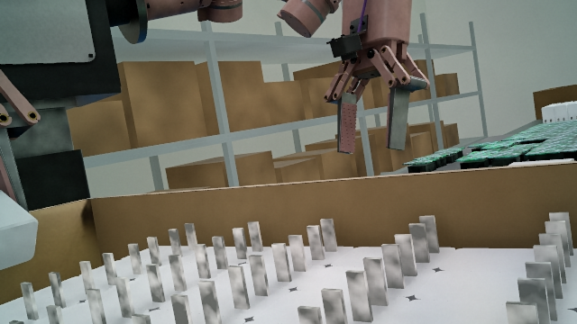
whats closer to the camera the white charger at pixel <287, 272> or the point at <147, 221>
The white charger at pixel <287, 272> is the nearer one.
whats closer to the camera the point at <388, 195> or the point at <94, 61>
The point at <388, 195> is the nearer one.
whats closer to the camera the point at <326, 268> or the point at <41, 53>
The point at <326, 268> is the nearer one.
whats closer to the camera the point at <55, 247> or the point at <563, 280>
The point at <563, 280> is the nearer one.
how far apart the point at <326, 268> and the white charger at pixel <287, 272>
I get 2.0 centimeters.
